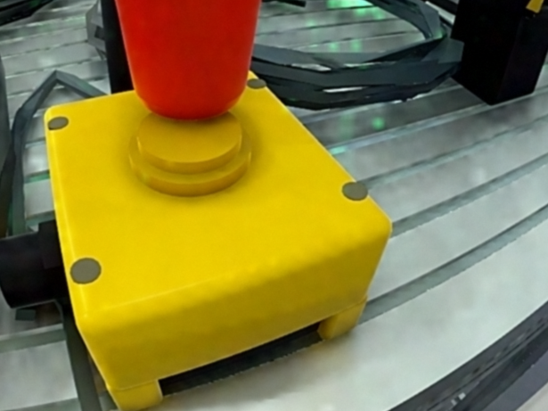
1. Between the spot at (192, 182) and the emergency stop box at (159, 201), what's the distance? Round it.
about 1 cm
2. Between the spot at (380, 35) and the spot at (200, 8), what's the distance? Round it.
about 25 cm
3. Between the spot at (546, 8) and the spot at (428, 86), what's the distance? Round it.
about 9 cm
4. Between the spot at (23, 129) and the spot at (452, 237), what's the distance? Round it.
about 18 cm
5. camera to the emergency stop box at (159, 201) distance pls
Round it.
about 10 cm
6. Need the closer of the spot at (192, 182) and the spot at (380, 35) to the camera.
the spot at (192, 182)
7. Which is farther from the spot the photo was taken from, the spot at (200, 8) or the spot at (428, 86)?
the spot at (428, 86)
